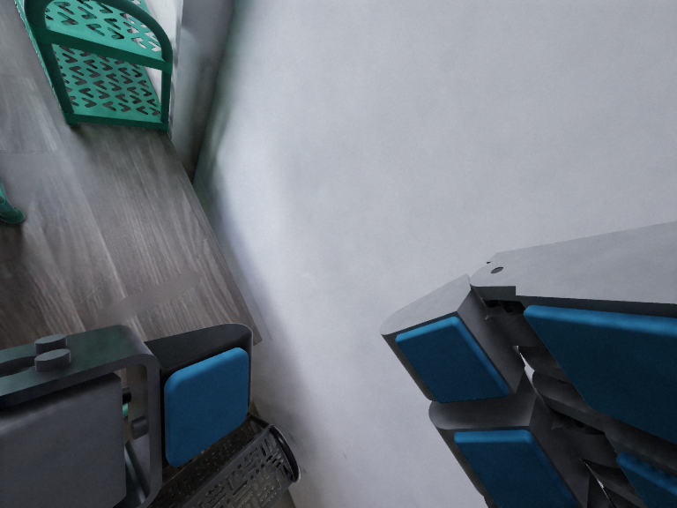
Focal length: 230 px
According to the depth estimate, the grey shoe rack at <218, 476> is 0.685 metres from the camera.
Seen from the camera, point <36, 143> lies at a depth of 0.498 metres.
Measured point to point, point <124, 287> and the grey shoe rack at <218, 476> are 0.638 metres apart.
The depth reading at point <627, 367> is 0.031 metres.
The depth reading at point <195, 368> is 0.051 metres.
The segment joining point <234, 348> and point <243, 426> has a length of 1.175 metres.
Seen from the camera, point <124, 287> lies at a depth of 0.506 metres.
